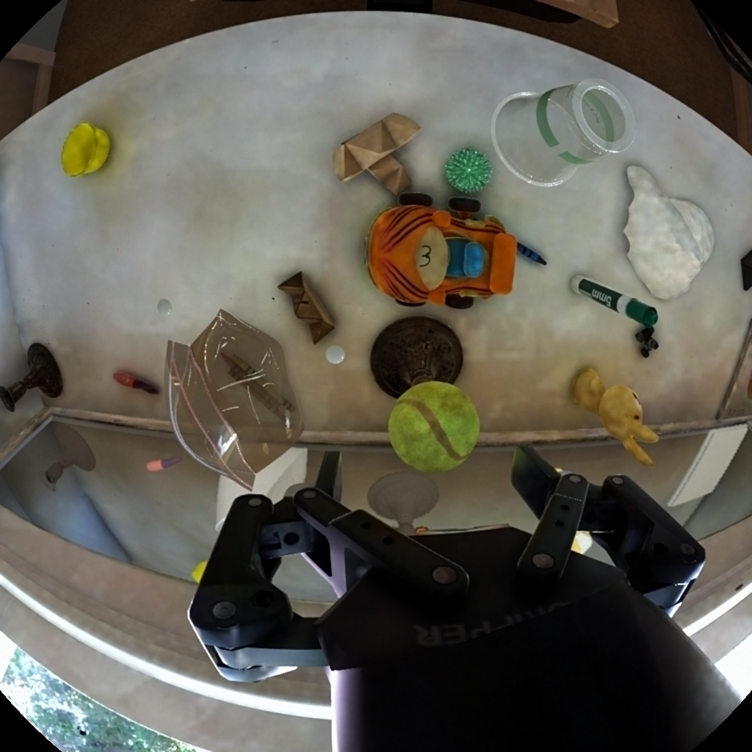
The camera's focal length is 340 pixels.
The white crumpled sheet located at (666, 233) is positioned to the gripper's right.
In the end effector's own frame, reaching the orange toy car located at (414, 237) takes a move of 0.3 cm right, 12.5 cm up and 8.9 cm forward.
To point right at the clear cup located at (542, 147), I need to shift 10.2 cm right and 20.4 cm up.
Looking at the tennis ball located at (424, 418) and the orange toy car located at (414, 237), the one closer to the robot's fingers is the tennis ball.
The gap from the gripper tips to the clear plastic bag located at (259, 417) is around 18.0 cm.
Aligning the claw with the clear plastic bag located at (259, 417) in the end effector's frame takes 12.9 cm left and 2.3 cm down.
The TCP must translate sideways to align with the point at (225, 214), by 16.5 cm left.
